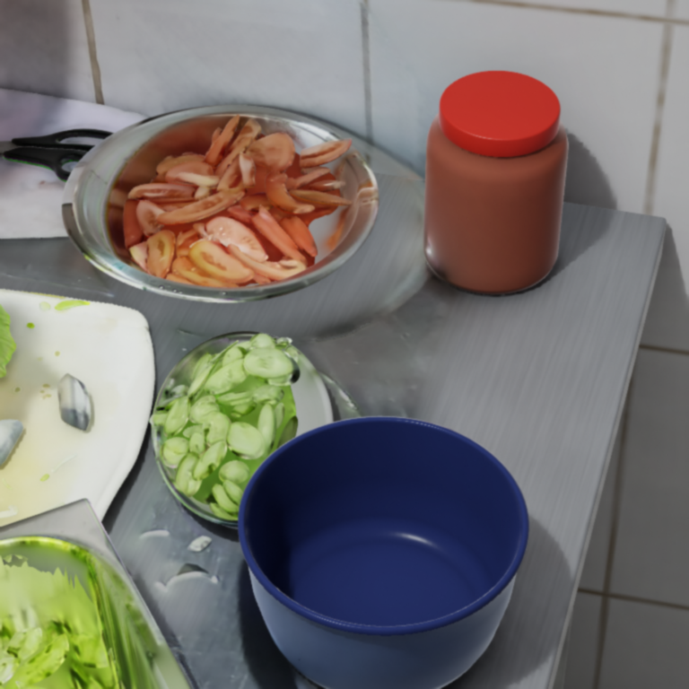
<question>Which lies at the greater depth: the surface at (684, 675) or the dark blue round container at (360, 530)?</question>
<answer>the surface at (684, 675)</answer>
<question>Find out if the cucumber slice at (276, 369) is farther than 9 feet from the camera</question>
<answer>no</answer>
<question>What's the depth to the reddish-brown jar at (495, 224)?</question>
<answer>around 5.0 feet</answer>
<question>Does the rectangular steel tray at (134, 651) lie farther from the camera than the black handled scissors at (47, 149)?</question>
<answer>no</answer>
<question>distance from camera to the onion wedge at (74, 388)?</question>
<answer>around 4.8 feet</answer>
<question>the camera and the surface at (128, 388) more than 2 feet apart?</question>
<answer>yes</answer>
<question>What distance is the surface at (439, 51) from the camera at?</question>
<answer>around 5.3 feet</answer>
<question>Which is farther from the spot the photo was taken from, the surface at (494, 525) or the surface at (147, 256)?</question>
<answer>the surface at (147, 256)</answer>
